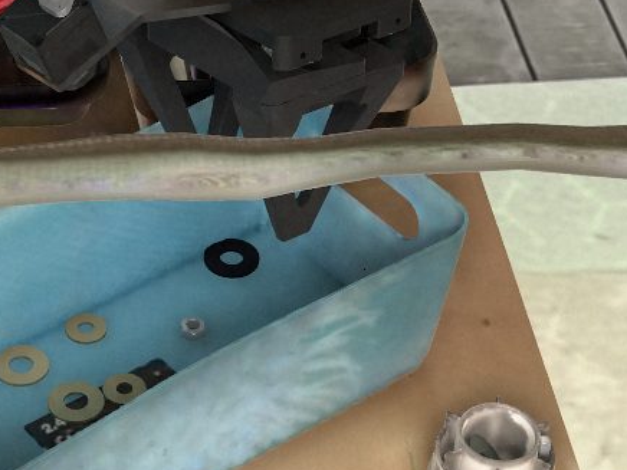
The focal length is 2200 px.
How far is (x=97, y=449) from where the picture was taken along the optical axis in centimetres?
77.9

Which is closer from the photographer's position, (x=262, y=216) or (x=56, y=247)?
(x=56, y=247)

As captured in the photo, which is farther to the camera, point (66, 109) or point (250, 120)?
point (66, 109)

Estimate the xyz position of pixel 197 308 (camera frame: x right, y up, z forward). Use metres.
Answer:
(-0.049, -0.031, 0.929)

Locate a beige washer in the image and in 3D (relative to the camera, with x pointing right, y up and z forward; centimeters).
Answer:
[55,395], at (-10.3, -6.5, 88.1)

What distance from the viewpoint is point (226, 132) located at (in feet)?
2.805

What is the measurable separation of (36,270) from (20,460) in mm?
81

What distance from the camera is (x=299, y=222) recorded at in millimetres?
823

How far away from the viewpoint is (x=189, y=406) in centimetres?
80.6

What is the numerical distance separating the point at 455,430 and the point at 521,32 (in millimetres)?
1599

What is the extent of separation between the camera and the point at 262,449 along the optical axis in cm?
86.2

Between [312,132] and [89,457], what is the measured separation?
0.677 ft

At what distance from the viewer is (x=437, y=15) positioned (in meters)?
2.434

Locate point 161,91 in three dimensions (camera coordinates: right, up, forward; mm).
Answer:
(-57, 54, 824)

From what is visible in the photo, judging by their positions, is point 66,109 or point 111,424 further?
point 66,109

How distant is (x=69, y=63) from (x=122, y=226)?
184 mm

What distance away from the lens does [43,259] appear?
35.00 inches

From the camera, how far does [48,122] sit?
939 mm

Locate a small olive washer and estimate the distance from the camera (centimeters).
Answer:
[121, 400], 88.2 centimeters
